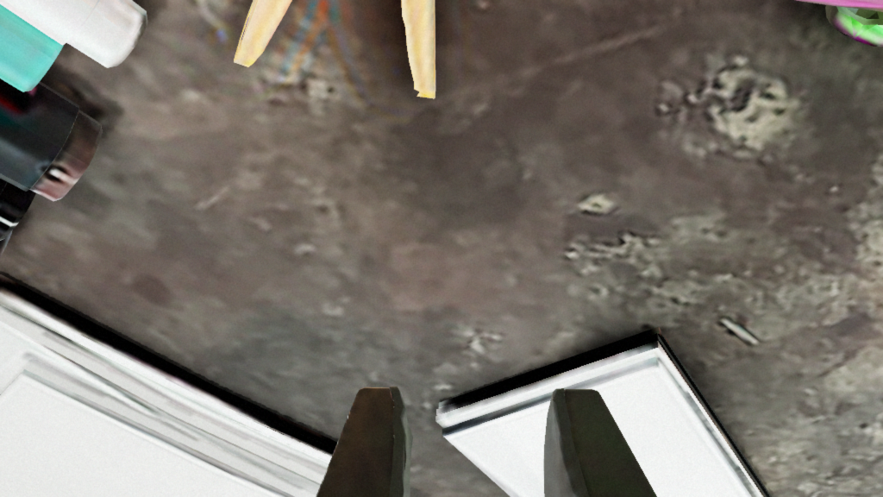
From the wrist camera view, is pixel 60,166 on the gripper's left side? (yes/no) Yes
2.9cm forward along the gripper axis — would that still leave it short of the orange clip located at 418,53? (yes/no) Yes
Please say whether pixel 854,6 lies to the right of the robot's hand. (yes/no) Yes
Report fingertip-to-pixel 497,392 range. 11.1cm
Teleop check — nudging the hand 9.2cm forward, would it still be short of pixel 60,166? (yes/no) No
